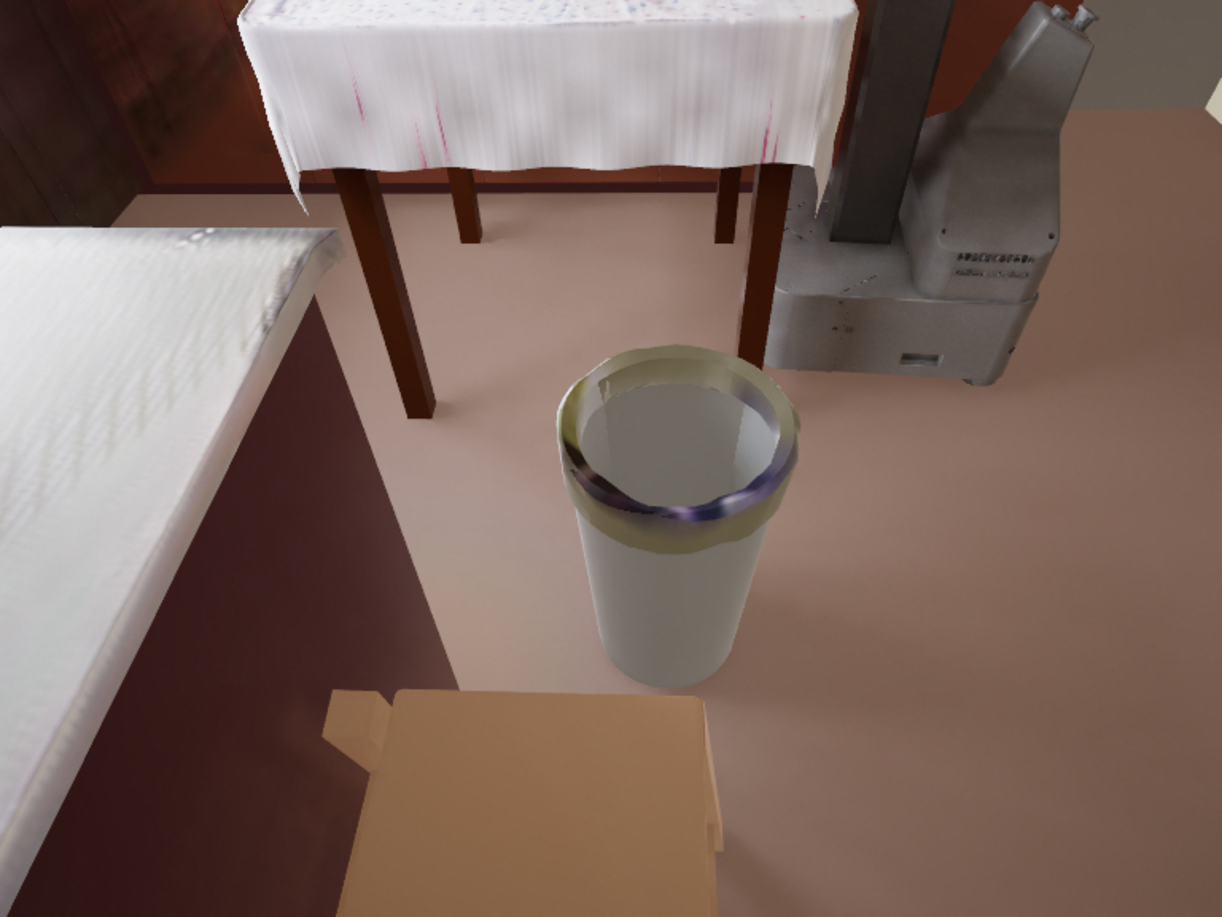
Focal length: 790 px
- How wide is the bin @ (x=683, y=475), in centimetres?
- Approximately 26.5 centimetres.
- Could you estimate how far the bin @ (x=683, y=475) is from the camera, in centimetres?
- Approximately 119.1 centimetres.
